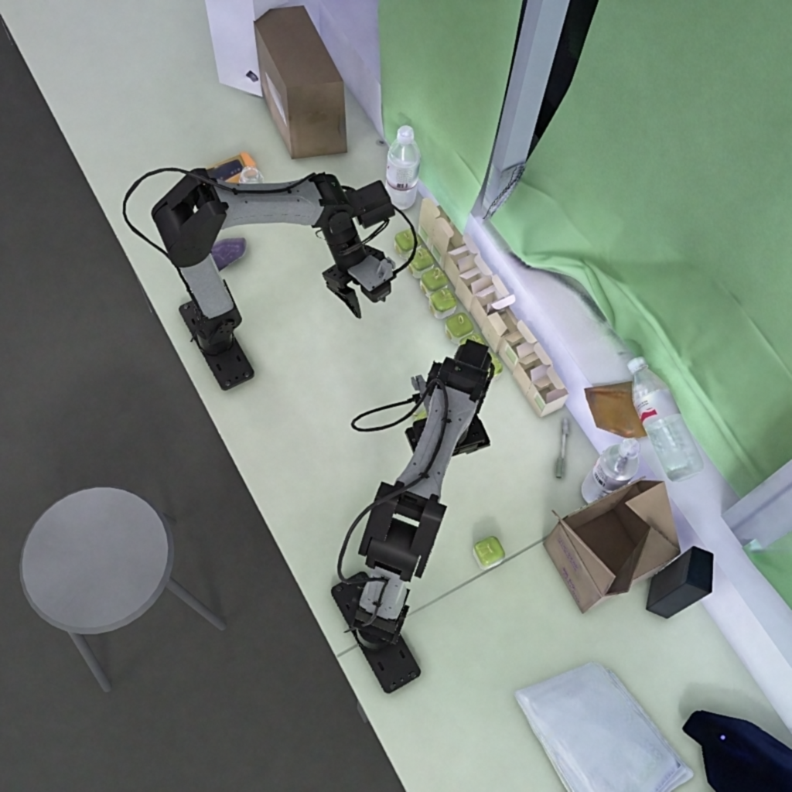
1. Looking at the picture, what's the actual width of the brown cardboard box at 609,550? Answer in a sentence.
The physical width of the brown cardboard box at 609,550 comes out to 0.16 meters.
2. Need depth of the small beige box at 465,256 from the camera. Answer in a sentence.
Looking through the camera, the small beige box at 465,256 is about 1.87 meters away.
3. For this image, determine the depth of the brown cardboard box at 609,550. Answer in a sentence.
Relative to the camera, the brown cardboard box at 609,550 sits at a depth of 1.65 meters.
